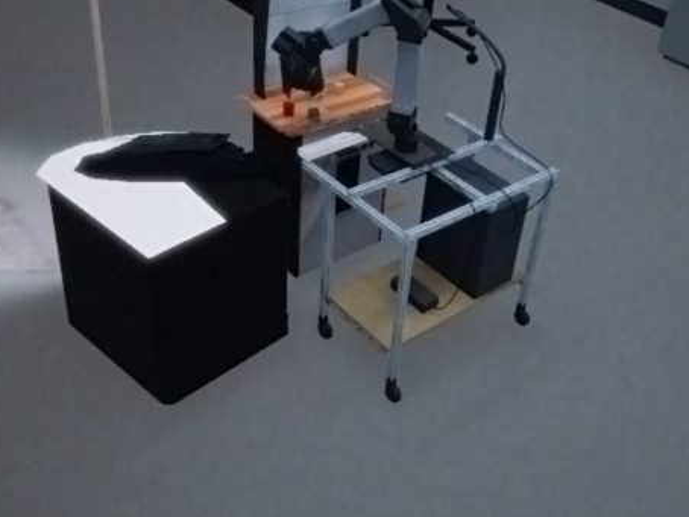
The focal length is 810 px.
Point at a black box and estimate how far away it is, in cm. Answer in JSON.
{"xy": [167, 252], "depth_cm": 180.8}
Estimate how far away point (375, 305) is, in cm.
221.3
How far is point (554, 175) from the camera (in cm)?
218.3
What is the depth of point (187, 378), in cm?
206.2
